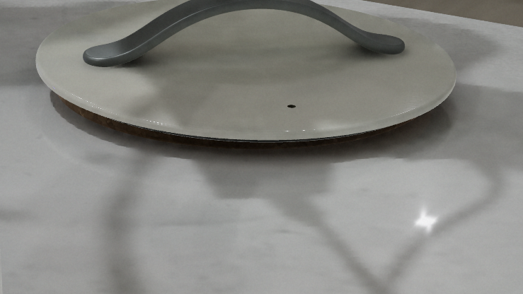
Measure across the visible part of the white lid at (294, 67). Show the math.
Actual size ≈ 19.9 cm
Edge pixels: (36, 67), (455, 67)
Size in pixels = 455 − 36 = 419 px
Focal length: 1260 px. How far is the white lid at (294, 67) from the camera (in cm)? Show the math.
Depth = focal length × actual size ÷ size in pixels = 1260 × 19.9 ÷ 419 = 59.8 cm
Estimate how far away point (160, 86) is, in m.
0.567
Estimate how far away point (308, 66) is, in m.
0.605
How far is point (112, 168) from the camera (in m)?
0.518
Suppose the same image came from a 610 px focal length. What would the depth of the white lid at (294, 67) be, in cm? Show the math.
Depth = focal length × actual size ÷ size in pixels = 610 × 19.9 ÷ 419 = 29.0 cm
